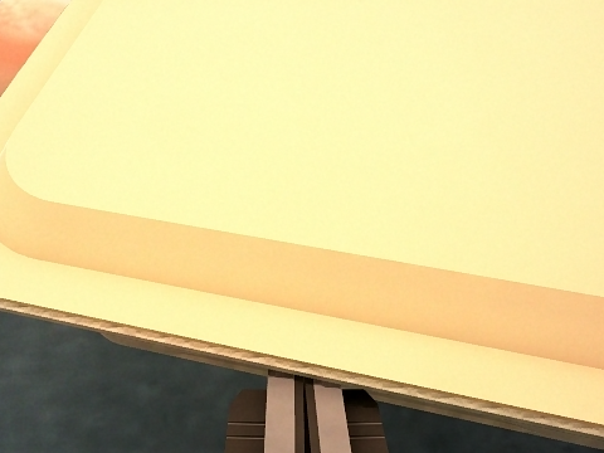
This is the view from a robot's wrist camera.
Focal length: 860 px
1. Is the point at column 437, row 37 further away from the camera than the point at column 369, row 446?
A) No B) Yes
B
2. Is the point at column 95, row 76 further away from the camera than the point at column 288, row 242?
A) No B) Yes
B
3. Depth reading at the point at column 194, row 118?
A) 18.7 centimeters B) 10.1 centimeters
A
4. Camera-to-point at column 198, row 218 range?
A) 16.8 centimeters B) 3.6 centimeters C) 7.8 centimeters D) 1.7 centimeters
A
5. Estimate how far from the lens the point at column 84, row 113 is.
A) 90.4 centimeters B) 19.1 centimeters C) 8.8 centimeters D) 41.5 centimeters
B
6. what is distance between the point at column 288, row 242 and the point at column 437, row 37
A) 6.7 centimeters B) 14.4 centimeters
A
